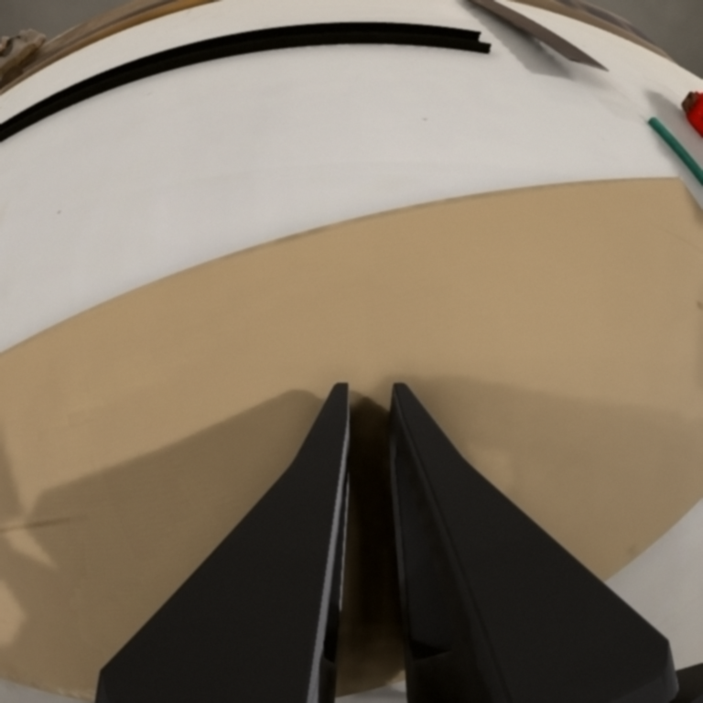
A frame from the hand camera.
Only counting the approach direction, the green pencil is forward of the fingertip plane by 4.8 in.
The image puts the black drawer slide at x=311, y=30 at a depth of 6.5 in.
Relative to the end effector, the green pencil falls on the right.
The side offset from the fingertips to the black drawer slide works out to 1.2 in left.
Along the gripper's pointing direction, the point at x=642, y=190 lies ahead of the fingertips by 3.3 in.
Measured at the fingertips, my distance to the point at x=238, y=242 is 2.7 in.
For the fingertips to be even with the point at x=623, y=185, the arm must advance 3.3 in.
